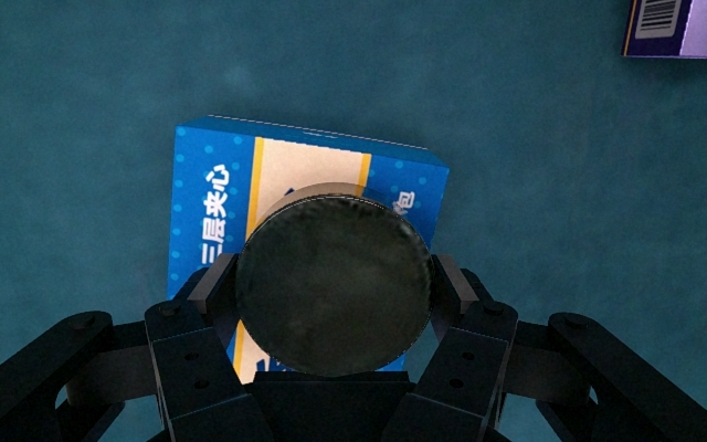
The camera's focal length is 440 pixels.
distance camera point (391, 243)
[inches] Roughly is fine.
Approximately 5 inches.
So how far is point (415, 287) from point (479, 422), in inches? Roughly is fine.
Approximately 3 inches.
Estimate depth: point (334, 207). [inches] Roughly is fine.
Approximately 5 inches.
From this vantage point, how far off is point (128, 392), in inches? Roughly is fine.
Approximately 4 inches.
